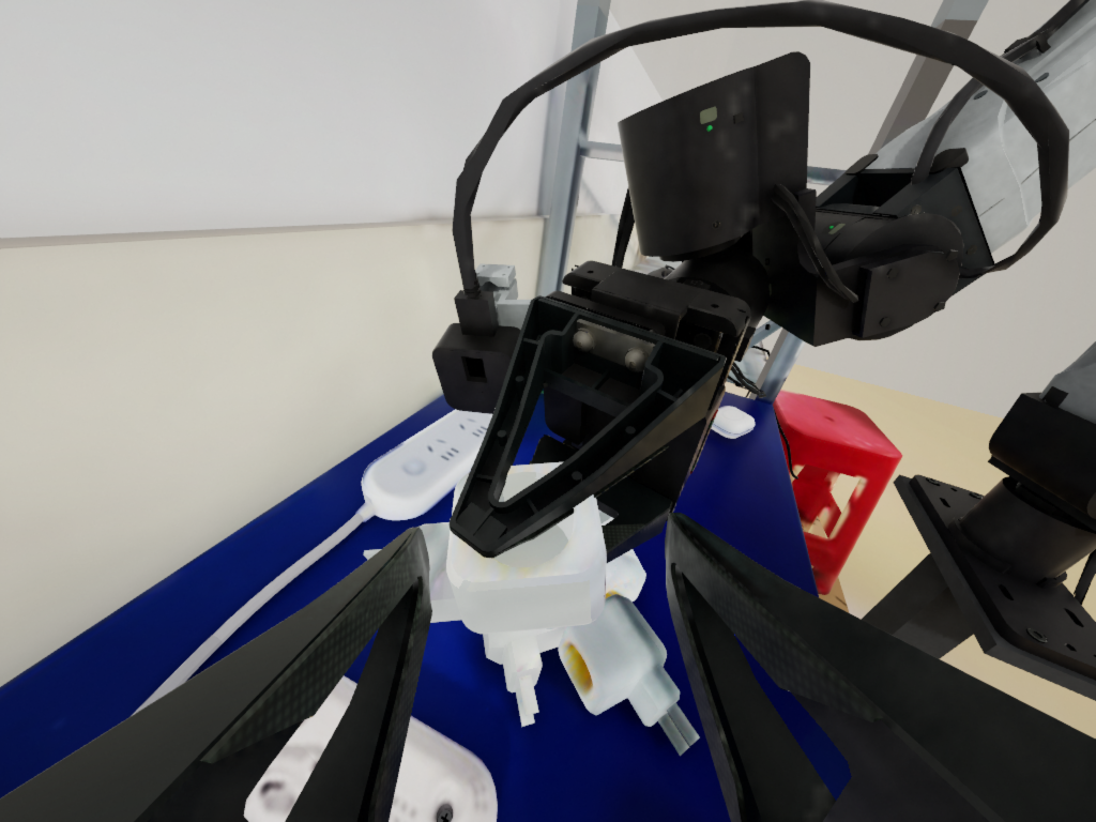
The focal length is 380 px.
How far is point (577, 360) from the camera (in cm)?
13.2
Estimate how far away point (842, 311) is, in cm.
17.2
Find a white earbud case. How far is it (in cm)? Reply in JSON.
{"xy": [735, 420], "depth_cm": 46.5}
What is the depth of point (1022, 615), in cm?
27.1
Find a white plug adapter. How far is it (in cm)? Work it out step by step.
Location: (634, 659)
Endpoints: (585, 707), (663, 665)
Span in the image = √((663 - 585)² + (707 - 665)²) = 89 px
Real span ≈ 4.7 cm
Depth = focal length × real span / span in the image = 380 × 4.7 / 89 = 20.1 cm
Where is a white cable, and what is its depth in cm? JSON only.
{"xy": [288, 575], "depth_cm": 23.3}
